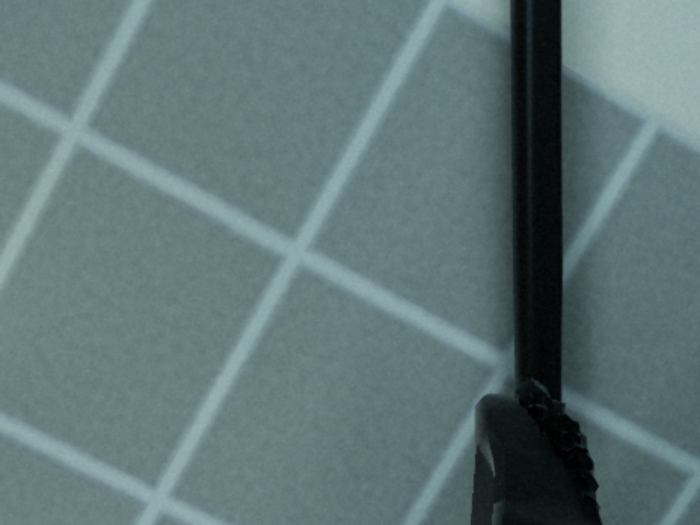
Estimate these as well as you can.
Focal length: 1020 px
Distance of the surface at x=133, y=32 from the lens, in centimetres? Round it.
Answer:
About 15 cm.
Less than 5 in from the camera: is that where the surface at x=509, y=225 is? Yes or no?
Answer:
No.
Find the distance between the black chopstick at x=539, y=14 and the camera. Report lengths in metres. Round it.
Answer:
About 0.15 m.
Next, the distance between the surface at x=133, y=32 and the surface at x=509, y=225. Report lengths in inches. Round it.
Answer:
About 3 in.
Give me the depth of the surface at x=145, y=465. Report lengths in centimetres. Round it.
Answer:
About 17 cm.
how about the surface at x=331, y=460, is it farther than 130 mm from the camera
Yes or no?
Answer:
Yes.
